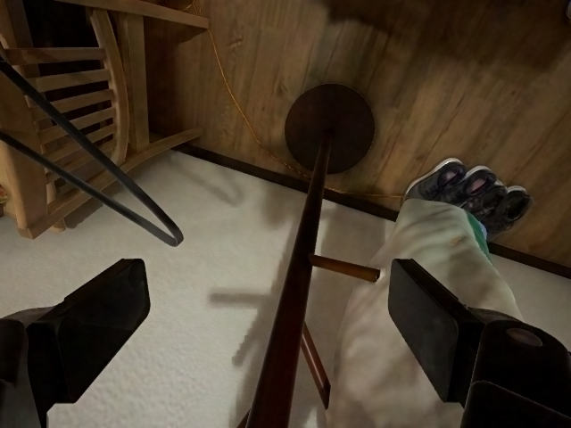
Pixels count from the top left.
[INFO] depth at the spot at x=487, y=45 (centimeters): 93.2
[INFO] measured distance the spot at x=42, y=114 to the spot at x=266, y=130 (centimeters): 84.6
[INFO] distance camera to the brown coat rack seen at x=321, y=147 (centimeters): 94.7
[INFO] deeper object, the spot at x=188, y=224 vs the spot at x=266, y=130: spot at x=266, y=130
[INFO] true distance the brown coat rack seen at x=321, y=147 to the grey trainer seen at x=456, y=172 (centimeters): 64.1
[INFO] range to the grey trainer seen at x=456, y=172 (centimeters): 114.1
